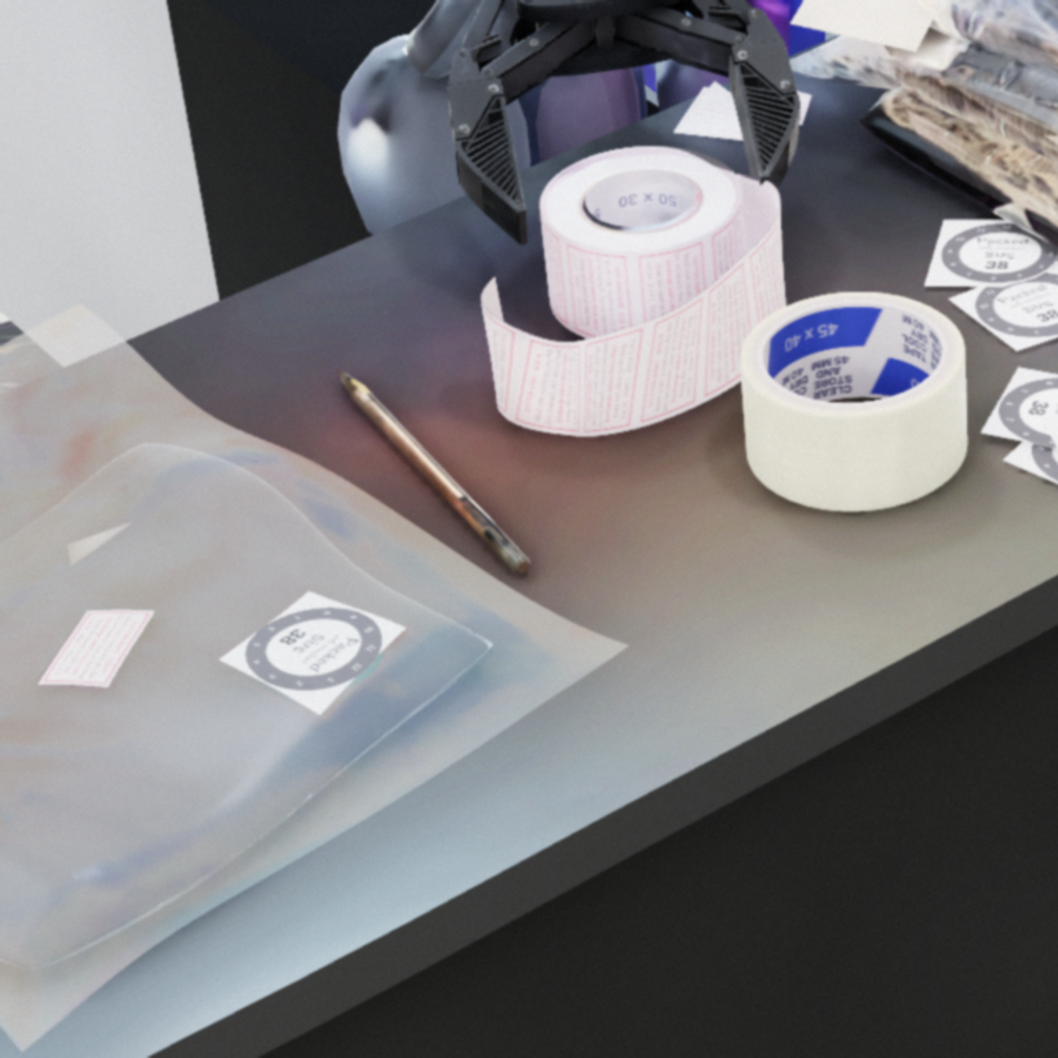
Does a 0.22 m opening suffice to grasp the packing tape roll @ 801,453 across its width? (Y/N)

Y

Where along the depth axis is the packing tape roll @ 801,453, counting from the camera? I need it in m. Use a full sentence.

The distance between the lens and the packing tape roll @ 801,453 is 1.39 m.

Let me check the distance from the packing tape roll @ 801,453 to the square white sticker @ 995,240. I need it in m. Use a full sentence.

Taking depth into account, the packing tape roll @ 801,453 and the square white sticker @ 995,240 are 0.21 m apart.

